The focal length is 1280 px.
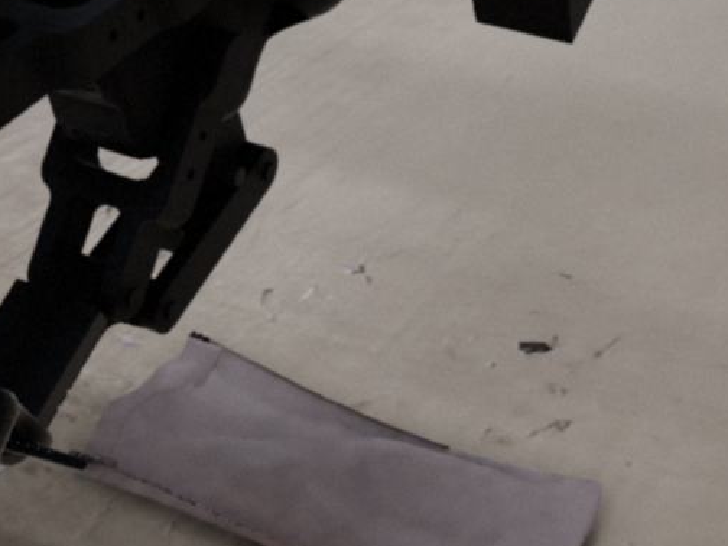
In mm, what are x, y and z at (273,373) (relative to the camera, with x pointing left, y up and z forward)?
(37, -41, 520)

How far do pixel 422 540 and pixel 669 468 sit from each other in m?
0.119

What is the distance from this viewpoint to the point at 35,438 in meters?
0.235

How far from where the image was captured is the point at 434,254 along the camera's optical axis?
2.037ft

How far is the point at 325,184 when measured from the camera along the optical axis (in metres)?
0.671

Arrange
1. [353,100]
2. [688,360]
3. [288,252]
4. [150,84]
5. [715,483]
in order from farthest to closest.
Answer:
[353,100], [288,252], [688,360], [715,483], [150,84]

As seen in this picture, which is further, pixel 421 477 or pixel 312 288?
pixel 312 288

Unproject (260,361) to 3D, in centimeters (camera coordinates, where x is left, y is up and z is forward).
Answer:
(4.4, -3.8, 54.9)

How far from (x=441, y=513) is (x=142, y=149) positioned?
229 mm

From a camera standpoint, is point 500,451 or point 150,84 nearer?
point 150,84

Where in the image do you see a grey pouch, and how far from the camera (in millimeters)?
(338, 465), 476 millimeters

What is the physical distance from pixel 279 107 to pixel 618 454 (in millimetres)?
320

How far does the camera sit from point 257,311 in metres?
0.578

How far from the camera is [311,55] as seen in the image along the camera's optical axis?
0.795 metres

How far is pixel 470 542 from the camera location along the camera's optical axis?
0.448 m

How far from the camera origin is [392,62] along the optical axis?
0.791m

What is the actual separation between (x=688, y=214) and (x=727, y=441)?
173mm

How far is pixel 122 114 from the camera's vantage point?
26.5cm
